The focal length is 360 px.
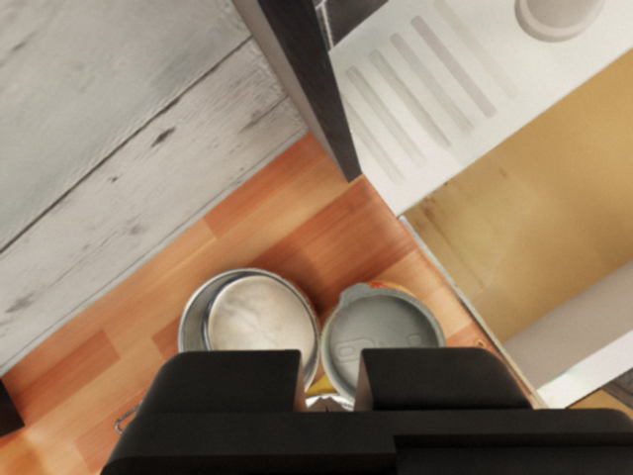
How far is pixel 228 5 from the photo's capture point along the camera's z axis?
11.6 centimetres

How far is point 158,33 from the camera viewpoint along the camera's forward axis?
109 mm

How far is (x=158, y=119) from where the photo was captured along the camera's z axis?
143mm

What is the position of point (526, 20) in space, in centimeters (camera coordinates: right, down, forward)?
(13.0, -13.4, 22.2)

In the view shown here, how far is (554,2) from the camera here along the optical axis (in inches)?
7.98

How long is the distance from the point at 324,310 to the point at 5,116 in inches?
7.63

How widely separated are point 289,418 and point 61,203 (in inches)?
6.08

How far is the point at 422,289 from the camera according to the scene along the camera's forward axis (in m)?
0.24

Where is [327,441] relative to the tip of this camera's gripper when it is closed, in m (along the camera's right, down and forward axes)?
(-0.002, -0.050, -0.116)

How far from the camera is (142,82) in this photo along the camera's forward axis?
12.2cm

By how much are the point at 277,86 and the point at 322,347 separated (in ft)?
0.44

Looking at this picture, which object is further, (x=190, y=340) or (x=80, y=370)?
(x=80, y=370)

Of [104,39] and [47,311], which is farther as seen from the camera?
[47,311]

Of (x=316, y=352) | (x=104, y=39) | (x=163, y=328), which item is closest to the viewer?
(x=104, y=39)

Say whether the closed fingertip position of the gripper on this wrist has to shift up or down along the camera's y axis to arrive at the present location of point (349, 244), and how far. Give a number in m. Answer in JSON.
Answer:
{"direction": "up", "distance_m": 0.067}

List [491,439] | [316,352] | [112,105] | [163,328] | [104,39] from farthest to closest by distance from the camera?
[163,328] > [316,352] > [112,105] > [104,39] > [491,439]

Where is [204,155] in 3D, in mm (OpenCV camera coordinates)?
(-60, -43, 190)

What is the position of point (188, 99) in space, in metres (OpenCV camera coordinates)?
(-0.051, -0.055, 0.144)

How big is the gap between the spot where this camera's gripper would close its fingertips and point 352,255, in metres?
0.11

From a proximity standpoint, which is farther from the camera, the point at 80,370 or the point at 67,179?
the point at 80,370

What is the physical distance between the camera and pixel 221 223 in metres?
0.26

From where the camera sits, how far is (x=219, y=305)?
10.25 inches

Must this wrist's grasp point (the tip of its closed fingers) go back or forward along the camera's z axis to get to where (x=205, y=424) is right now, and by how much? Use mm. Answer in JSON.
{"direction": "back", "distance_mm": 113}

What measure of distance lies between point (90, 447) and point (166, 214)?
20.3cm

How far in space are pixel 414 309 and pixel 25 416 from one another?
32.0cm

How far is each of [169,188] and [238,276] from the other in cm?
8.4

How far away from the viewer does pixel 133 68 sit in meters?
0.12
